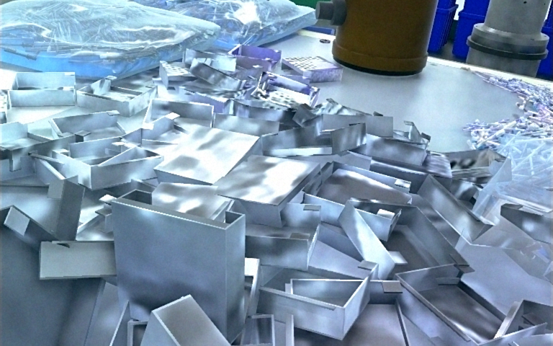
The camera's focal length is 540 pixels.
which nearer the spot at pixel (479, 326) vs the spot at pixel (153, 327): The spot at pixel (153, 327).
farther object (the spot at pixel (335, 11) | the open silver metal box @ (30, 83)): The spot at pixel (335, 11).
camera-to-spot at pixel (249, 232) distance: 9.5 inches.
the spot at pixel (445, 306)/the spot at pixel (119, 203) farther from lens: The spot at pixel (445, 306).
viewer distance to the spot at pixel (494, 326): 8.5 inches.
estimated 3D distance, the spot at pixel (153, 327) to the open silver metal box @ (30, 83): 13.3 inches.
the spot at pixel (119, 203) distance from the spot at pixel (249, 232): 3.2 inches.
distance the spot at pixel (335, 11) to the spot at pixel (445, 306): 14.6 inches.
